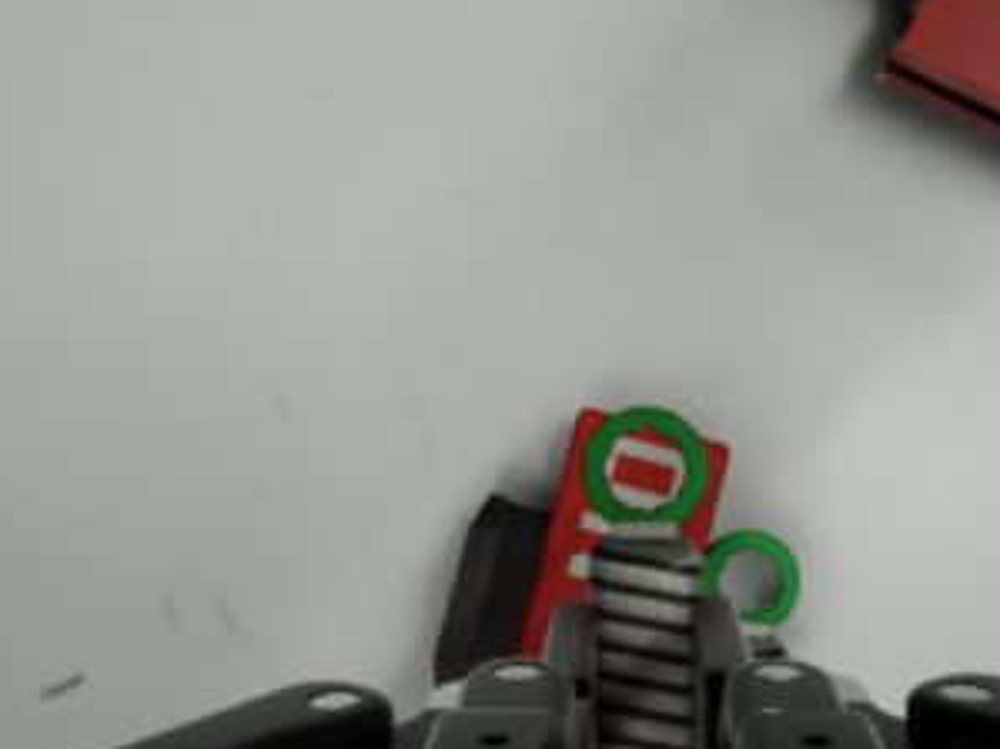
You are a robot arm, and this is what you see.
- lateral and vertical TCP move to the ring at (991, 71): 0.062 m right, 0.092 m up.
- the ring at (991, 71) forward separation from the fingertips along the gripper's pointing direction: 0.041 m.
